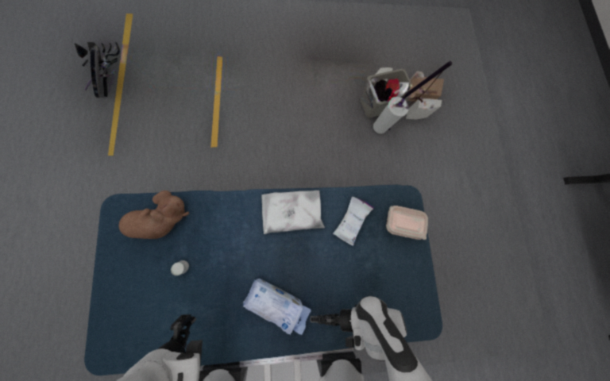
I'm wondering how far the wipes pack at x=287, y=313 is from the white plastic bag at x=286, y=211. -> approximately 41.2 cm
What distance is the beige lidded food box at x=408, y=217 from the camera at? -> approximately 97.3 cm
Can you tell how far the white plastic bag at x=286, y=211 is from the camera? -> approximately 95.4 cm
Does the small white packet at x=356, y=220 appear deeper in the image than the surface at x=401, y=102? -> nope
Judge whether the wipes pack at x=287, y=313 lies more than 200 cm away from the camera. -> nope
